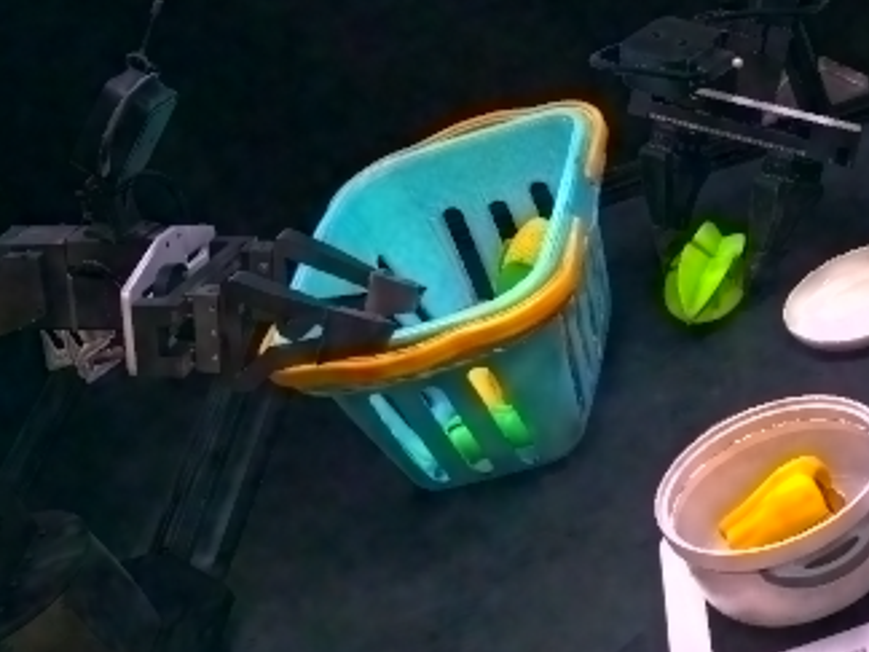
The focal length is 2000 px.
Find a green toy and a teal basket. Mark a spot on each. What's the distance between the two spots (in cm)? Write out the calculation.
Green toy: pixel (709, 301), depth ≈ 122.9 cm
Teal basket: pixel (494, 162), depth ≈ 128.0 cm
Offset across the image ≈ 16.6 cm
Depth offset = 128.0 − 122.9 = 5.1 cm
Distance = √(offset across the image² + depth offset²) = √(16.6² + 5.1²) = 17.4 cm
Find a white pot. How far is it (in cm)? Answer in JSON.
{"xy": [741, 452], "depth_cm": 98.8}
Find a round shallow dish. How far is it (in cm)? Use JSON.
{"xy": [846, 296], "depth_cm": 121.1}
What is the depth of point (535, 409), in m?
1.146
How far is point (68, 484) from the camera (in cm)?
139.2
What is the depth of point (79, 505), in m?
1.361
